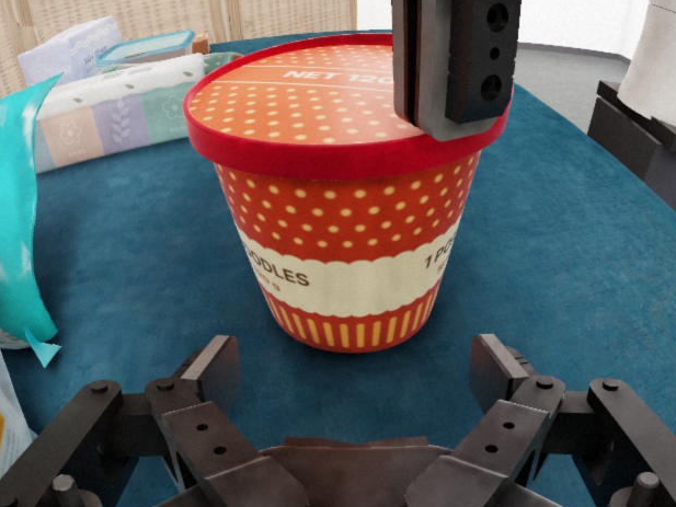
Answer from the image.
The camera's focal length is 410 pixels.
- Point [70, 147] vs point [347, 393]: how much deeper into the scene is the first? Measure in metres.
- 0.159 meters.
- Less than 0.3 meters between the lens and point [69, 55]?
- Nope.
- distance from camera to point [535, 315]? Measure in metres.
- 0.200 meters.
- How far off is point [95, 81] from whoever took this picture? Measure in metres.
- 0.319 meters.
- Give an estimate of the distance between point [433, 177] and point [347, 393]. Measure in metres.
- 0.105 meters.
